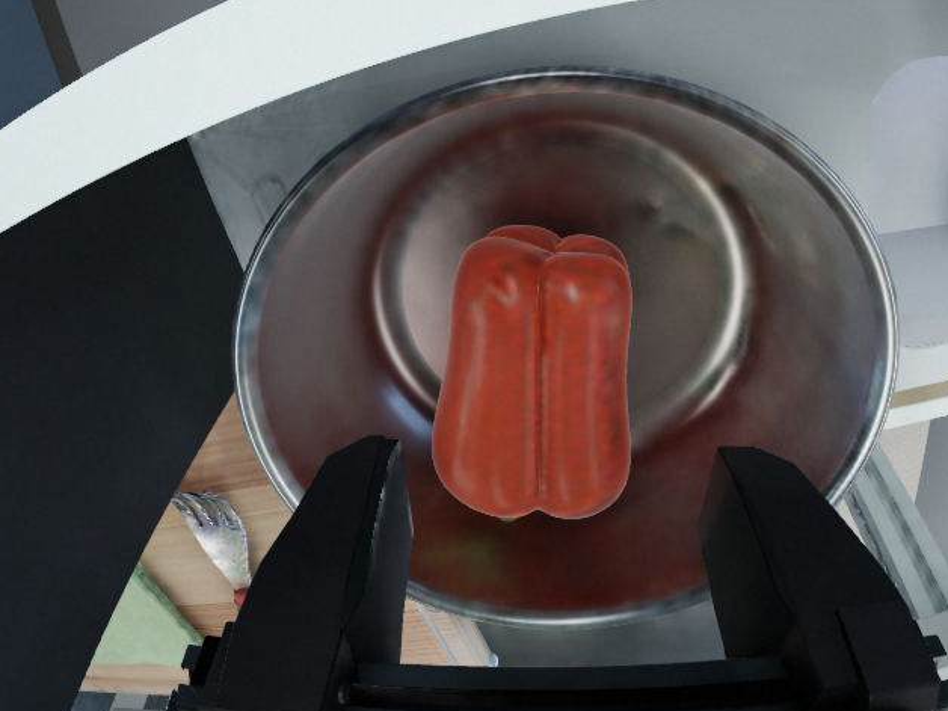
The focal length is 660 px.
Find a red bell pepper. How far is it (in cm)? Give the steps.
Pixel: (535, 391)
Endpoints: (530, 513), (533, 226)
Span in the image = √((533 - 530)² + (513 - 226)²) = 287 px
True span ≈ 5.7 cm
Distance from the camera = focal length × true span / span in the image = 660 × 5.7 / 287 = 13.1 cm
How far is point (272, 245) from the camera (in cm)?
9.3
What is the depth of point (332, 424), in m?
0.14
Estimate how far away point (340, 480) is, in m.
0.09
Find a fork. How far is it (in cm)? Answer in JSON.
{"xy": [216, 542], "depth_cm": 23.0}
